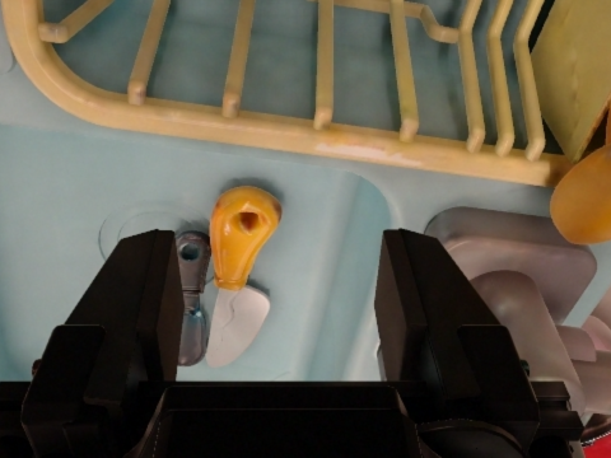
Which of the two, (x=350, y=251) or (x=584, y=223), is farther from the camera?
(x=350, y=251)

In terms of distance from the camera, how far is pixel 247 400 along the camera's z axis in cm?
6.9

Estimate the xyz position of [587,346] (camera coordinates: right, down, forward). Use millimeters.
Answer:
(80, 33, 176)

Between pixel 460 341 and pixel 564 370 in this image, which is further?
pixel 564 370

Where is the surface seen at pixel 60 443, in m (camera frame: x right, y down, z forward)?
(-0.039, 0.034, 0.096)

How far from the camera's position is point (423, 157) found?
0.17m

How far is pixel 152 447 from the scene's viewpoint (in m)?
0.07

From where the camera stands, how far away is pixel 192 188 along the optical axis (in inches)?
10.32

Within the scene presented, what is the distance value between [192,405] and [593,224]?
0.414 ft

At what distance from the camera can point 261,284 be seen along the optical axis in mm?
300

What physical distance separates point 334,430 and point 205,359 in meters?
0.28

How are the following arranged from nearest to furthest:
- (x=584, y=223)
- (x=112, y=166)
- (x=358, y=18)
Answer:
1. (x=584, y=223)
2. (x=358, y=18)
3. (x=112, y=166)

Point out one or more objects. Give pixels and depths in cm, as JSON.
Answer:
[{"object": "beige drying rack", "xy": [578, 79], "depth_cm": 17.6}, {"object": "yellow handled white utensil", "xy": [236, 311], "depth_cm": 30.4}]

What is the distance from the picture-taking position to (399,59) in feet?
0.60

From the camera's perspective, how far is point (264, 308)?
0.30 m

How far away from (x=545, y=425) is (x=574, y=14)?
127 mm

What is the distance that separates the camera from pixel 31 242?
27.9 cm

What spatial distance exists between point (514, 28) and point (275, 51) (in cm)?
8.5
